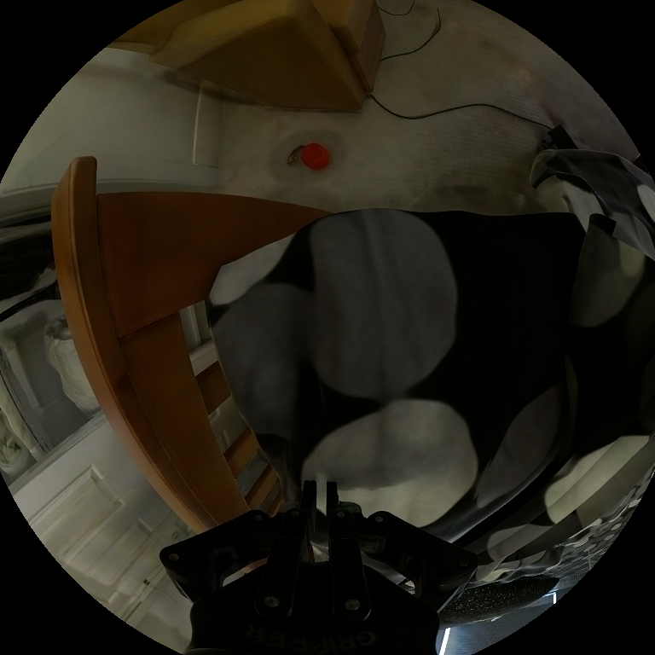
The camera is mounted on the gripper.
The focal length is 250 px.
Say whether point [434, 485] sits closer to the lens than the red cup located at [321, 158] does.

Yes.

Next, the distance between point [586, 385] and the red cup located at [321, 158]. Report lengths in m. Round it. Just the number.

0.95

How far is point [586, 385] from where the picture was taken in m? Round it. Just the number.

0.09

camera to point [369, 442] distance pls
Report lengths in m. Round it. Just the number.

0.12

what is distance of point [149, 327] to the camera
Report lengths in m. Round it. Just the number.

0.12

